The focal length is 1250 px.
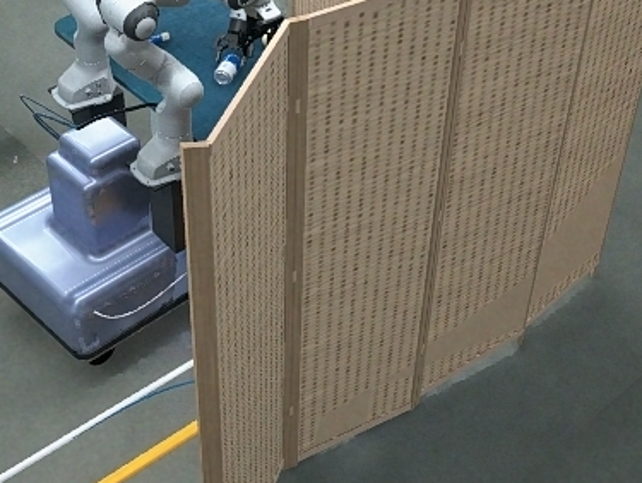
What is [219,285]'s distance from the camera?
290.5 cm

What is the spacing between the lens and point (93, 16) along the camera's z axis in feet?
13.338

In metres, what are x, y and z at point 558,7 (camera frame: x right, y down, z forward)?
(0.663, -0.651, 3.463)

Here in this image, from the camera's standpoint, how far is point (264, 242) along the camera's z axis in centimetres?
319.7

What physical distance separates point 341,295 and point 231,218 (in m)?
0.890

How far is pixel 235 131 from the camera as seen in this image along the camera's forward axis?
273.0 centimetres

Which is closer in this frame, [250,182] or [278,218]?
[250,182]

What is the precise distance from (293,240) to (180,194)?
0.825 metres

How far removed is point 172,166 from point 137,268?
42.6 cm

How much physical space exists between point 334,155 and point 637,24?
1249 millimetres

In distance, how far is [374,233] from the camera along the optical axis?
3.589 m

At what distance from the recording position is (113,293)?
4.182 metres

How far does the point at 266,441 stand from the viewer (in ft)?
12.414

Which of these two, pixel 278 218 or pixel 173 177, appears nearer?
pixel 278 218

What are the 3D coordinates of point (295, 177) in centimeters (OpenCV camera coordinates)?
(-6.7, -16.8, 325.3)

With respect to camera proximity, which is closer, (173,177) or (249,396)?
(249,396)

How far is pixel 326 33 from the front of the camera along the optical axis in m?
2.997
